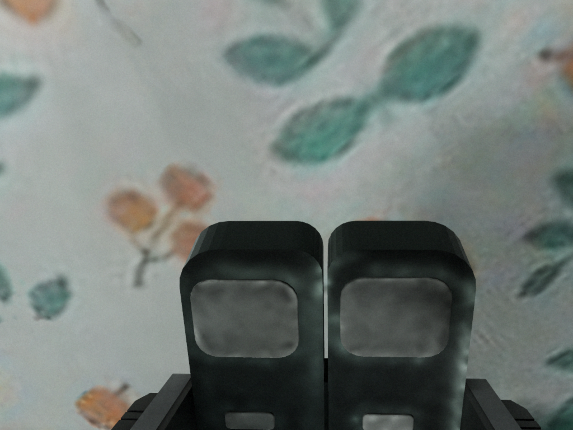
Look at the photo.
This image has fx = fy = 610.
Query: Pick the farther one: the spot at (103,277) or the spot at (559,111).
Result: the spot at (103,277)
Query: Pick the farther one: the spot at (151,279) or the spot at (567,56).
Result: the spot at (151,279)
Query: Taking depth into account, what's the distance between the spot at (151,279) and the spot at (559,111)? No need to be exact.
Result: 16 centimeters
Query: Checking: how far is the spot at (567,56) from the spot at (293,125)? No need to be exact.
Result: 9 centimeters
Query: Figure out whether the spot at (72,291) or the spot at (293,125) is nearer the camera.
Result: the spot at (293,125)
